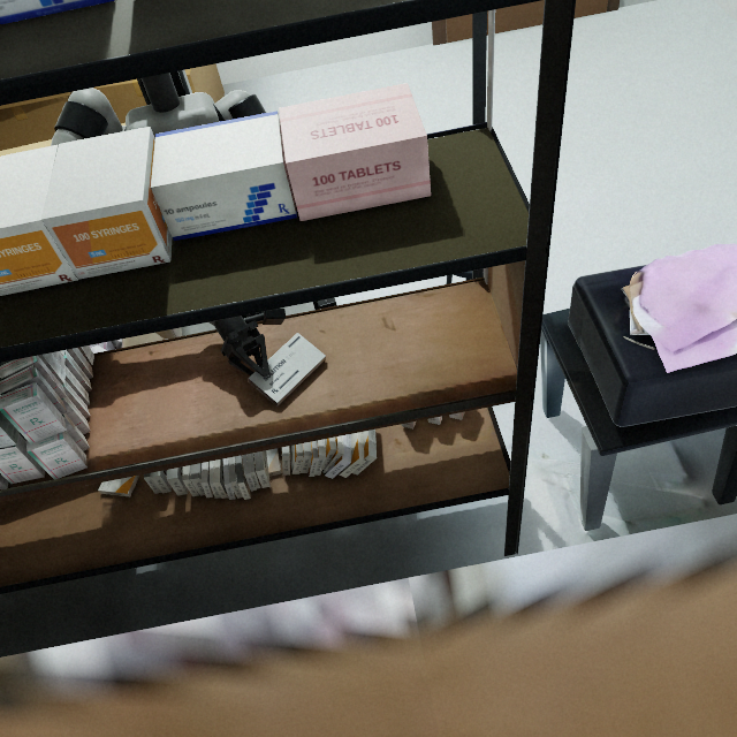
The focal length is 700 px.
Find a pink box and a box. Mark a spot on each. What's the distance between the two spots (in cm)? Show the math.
Pink box: at (377, 130), depth ≈ 108.1 cm
Box: at (97, 177), depth ≈ 107.5 cm
Gap in the image plane ≈ 43.5 cm
Depth gap = 108.1 - 107.5 = 0.6 cm
Straight-line distance = sqrt(gap in the image plane^2 + depth gap^2) = sqrt(43.5^2 + 0.6^2) = 43.5 cm
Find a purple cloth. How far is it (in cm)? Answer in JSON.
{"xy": [709, 303], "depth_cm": 146.1}
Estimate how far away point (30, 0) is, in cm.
82.4
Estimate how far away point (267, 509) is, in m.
1.658
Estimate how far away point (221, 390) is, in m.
1.430
